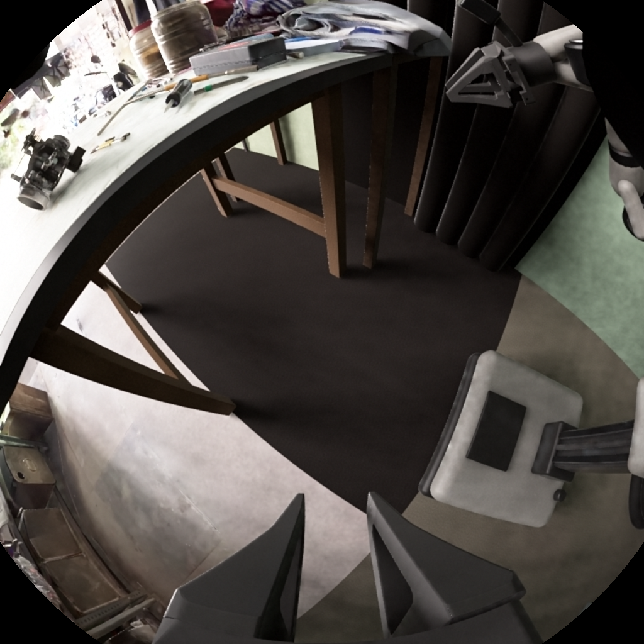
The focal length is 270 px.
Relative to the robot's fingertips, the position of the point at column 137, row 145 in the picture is higher.
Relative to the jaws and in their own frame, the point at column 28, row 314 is 271 mm to the left, 80 mm up and 48 mm forward.
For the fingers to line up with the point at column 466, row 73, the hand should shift 158 mm to the right.
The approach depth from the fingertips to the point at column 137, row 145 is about 141 mm.
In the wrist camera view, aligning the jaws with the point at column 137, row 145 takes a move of 218 mm to the left and 267 mm up.
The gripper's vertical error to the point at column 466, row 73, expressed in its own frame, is 350 mm up.
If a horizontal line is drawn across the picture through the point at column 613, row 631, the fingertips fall above it.
